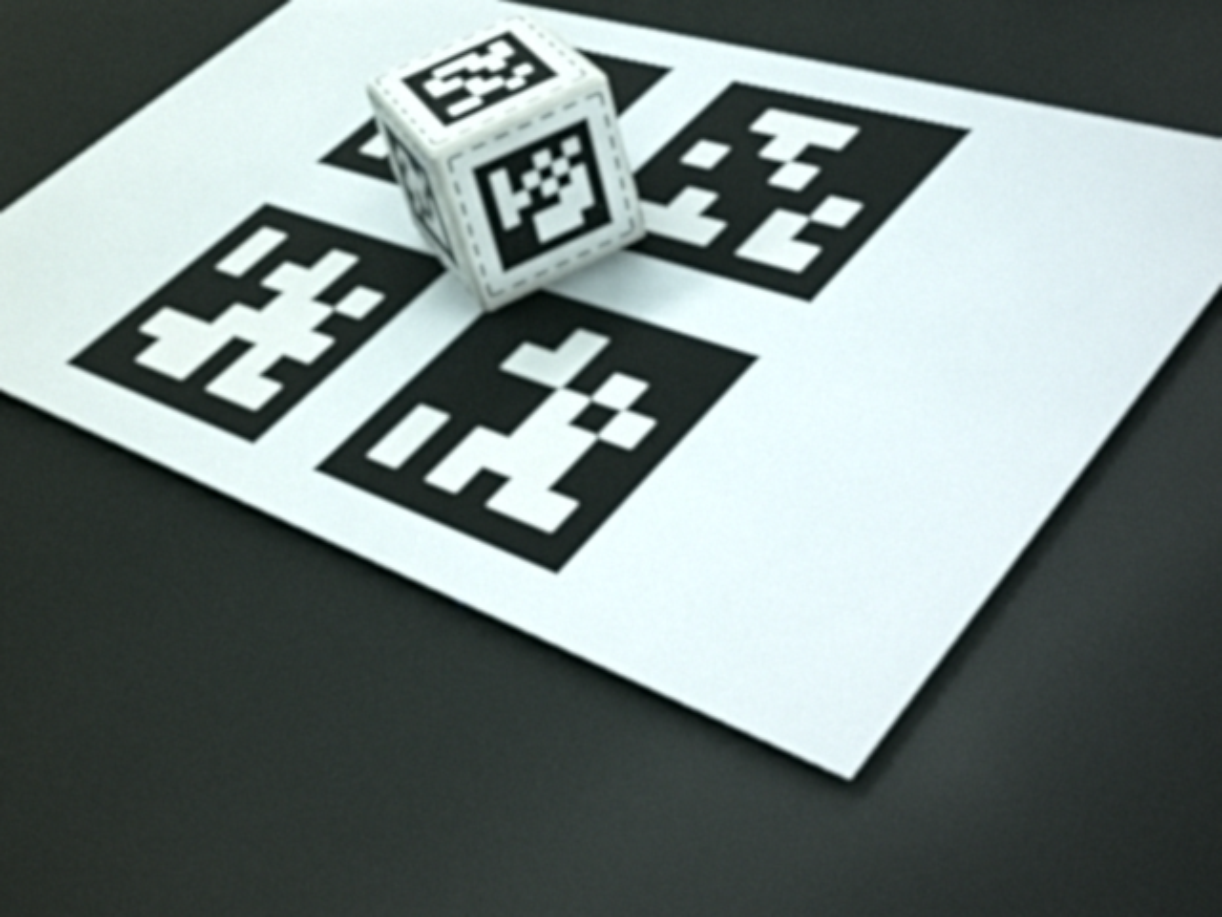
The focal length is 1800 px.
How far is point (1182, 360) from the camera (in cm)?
24.4
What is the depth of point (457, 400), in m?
0.27
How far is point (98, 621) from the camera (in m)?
0.25
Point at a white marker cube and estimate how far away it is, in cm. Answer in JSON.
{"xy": [510, 127], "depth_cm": 26.5}
